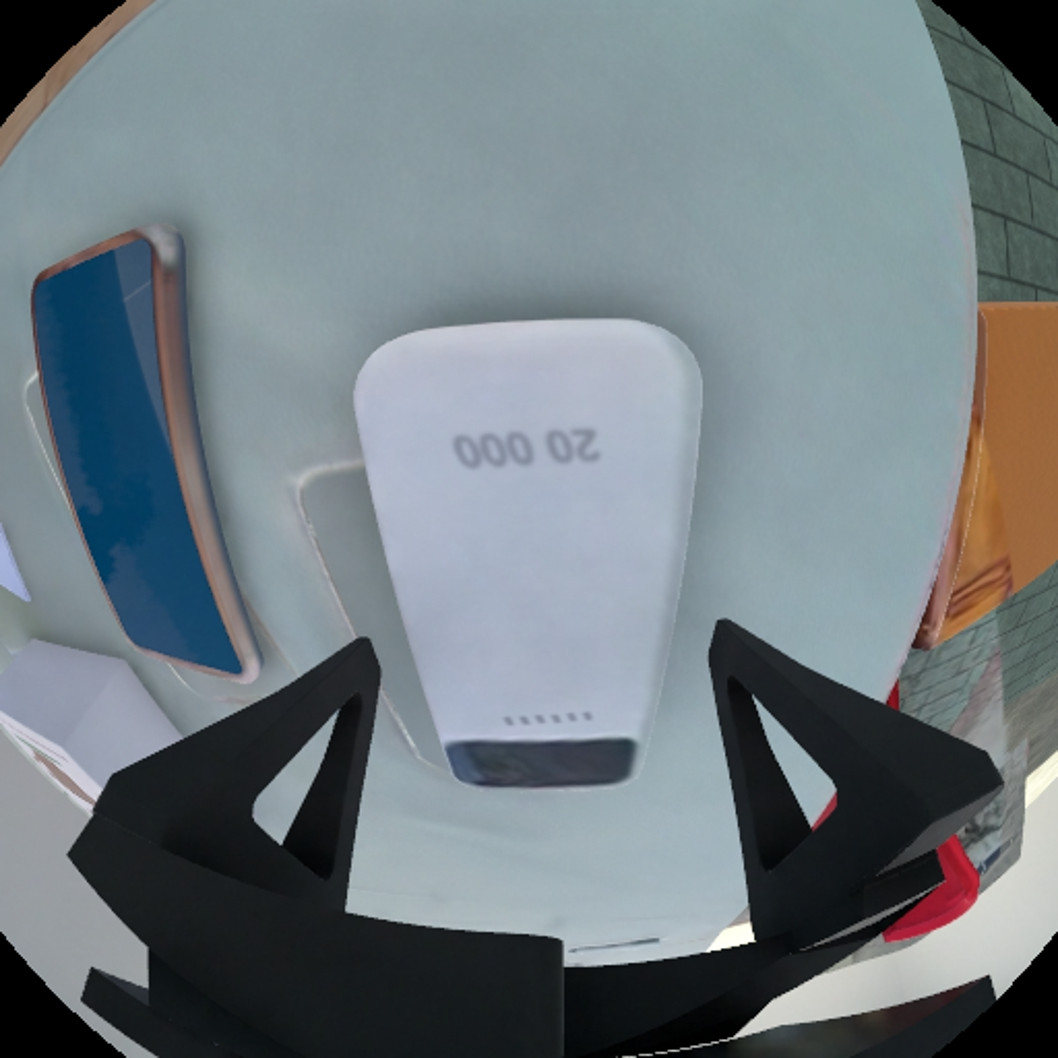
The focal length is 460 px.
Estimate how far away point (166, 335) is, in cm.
9.0
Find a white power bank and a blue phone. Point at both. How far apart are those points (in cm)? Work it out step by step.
White power bank: at (563, 627), depth ≈ 10.8 cm
Blue phone: at (137, 282), depth ≈ 8.1 cm
Gap in the image plane ≈ 14.9 cm
Depth gap = 10.8 - 8.1 = 2.7 cm
Distance = sqrt(gap in the image plane^2 + depth gap^2) = sqrt(14.9^2 + 2.7^2) = 15.1 cm
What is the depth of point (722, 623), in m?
0.10
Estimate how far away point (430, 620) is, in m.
0.11
